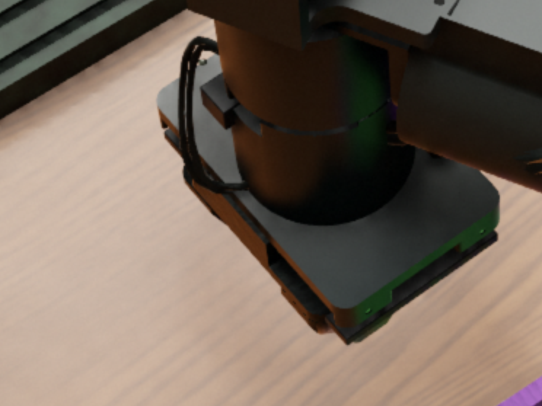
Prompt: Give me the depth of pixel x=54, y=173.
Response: Roughly 116.4 cm

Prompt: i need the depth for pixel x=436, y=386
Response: Roughly 110.6 cm

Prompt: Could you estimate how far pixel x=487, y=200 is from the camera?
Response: Roughly 88.7 cm

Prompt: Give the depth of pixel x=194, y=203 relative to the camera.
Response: Roughly 115.4 cm

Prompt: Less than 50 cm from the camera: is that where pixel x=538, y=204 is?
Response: No

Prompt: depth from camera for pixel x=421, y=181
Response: Roughly 89.2 cm

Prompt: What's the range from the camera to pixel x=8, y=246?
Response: Roughly 114.6 cm

